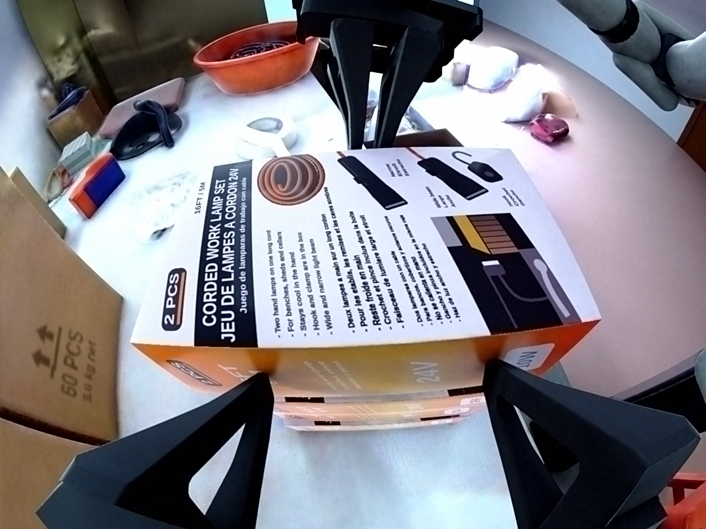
Input: Estimate depth: the surface at x=89, y=258.
Output: About 18.1 inches
Input: What's the distance to the black holder at x=158, y=123 from the camera position?
Output: About 25.7 inches
Input: Tell me the depth offset from the surface at x=529, y=445 to the surface at x=270, y=514.
Output: About 6.7 inches
Input: Work out whether the surface at x=390, y=249 or the surface at x=597, y=332 is the more distant one.
Output: The surface at x=597, y=332
Input: whether the surface at x=631, y=229 is farther from the viewer than the surface at x=256, y=26
Output: Yes
Input: If you stretched a string from the black holder at x=158, y=123 straight to the surface at x=390, y=249, how long would it be?
Output: About 31.9 inches
Input: How far from the surface at x=631, y=229 is the surface at x=256, y=26?
Output: About 76.3 inches
